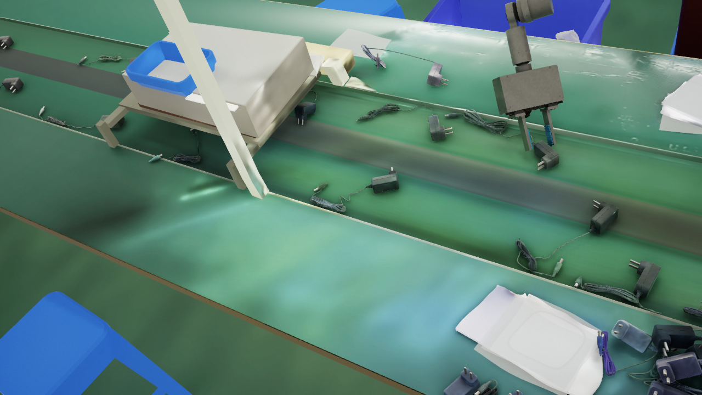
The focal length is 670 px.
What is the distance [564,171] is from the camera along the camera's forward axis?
150.7cm

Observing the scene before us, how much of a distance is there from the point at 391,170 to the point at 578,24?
0.928 metres

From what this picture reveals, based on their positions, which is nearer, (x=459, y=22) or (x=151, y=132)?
(x=151, y=132)

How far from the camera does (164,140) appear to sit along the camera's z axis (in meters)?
1.919

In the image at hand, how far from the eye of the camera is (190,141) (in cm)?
188.9

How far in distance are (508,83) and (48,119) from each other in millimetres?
1441

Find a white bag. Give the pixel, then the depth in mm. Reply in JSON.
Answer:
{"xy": [550, 332], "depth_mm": 1218}

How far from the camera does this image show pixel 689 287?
1248mm

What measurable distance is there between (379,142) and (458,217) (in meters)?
0.333

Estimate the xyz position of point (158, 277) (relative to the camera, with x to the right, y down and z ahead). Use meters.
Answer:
(-0.447, 0.185, 1.552)

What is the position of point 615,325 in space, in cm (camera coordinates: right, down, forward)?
(46.3, 22.4, 117.2)

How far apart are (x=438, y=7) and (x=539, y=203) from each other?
953 mm

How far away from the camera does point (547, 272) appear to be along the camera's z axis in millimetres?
1339

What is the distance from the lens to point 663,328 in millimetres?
1132

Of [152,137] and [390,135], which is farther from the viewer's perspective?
[152,137]

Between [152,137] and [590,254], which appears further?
[152,137]

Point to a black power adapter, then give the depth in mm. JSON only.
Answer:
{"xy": [553, 159], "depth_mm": 1500}

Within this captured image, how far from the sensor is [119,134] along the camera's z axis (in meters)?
1.988

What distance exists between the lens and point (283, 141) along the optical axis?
1796 millimetres
